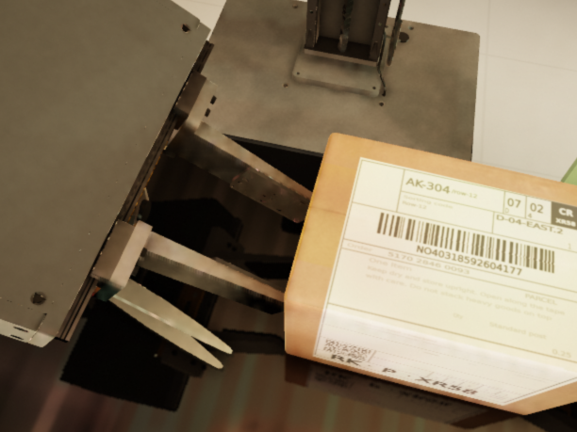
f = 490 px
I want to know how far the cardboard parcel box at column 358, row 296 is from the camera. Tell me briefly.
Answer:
Its depth is about 189 mm.
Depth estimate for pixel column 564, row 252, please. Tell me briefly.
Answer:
It's about 198 mm away.
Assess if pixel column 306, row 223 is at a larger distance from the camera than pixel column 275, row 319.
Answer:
No
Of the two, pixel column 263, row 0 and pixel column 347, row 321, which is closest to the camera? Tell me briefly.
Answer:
Pixel column 347, row 321 is nearer the lens.
